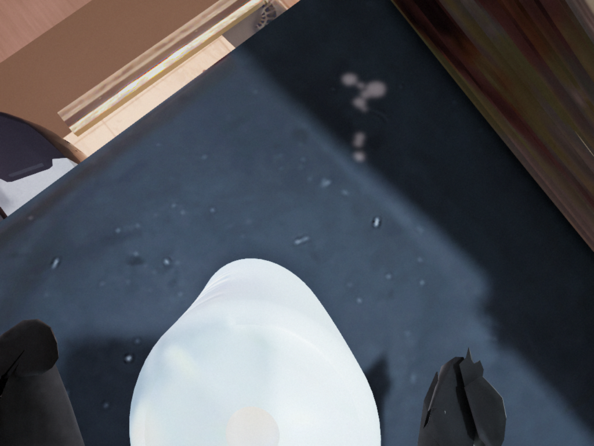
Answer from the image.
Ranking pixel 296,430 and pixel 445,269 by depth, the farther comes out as pixel 445,269.
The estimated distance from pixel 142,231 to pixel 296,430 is 12.9 centimeters.
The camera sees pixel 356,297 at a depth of 19.2 centimeters.
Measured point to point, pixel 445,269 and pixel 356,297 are 4.1 centimeters apart.
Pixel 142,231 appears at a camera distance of 19.7 centimeters.
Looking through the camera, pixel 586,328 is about 18.9 centimeters away.
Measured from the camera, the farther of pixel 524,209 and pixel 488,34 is pixel 524,209.
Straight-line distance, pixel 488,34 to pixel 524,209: 7.9 centimeters.
